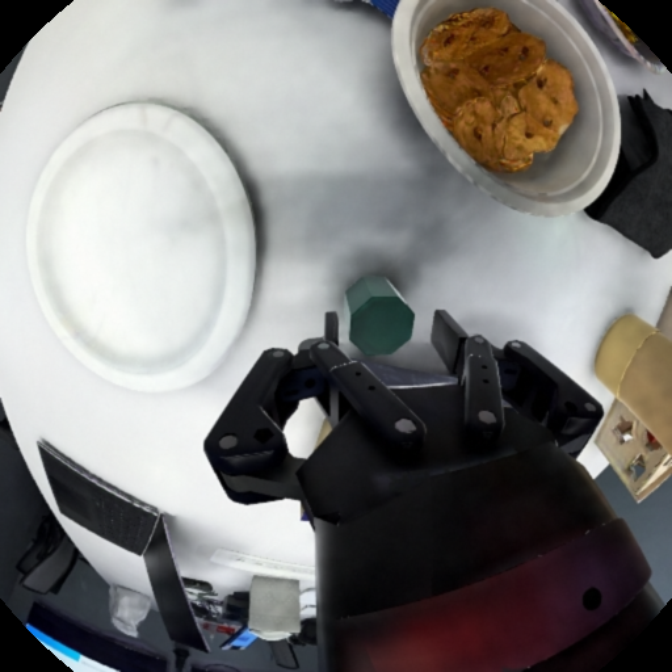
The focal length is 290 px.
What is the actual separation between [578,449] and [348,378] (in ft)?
0.31

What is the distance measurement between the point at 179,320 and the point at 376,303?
145 mm

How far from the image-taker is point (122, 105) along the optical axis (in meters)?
0.11

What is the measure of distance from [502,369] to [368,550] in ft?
0.36

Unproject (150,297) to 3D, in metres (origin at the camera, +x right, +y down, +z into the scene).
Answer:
(-0.139, -0.029, 0.187)

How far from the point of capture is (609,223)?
0.504 feet

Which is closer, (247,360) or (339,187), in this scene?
(339,187)

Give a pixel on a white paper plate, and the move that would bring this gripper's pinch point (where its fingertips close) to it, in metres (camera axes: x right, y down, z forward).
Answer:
(160,315), offset (-0.162, -0.007, 0.023)

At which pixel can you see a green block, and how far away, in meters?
(383, 326), 0.166 meters

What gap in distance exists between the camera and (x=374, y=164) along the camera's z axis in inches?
6.25

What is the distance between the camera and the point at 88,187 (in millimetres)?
142

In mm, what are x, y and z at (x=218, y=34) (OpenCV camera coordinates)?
(-76, -194, 106)

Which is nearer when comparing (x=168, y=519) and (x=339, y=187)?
(x=339, y=187)

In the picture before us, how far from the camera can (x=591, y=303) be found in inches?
8.35

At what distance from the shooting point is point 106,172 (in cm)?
14.0

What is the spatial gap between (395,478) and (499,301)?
192 millimetres

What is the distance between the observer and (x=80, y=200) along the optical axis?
14.5 centimetres

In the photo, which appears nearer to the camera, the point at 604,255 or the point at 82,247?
the point at 82,247

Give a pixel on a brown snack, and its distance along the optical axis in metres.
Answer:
[445, 85], 0.116 metres

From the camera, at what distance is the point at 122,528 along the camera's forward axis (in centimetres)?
37.0
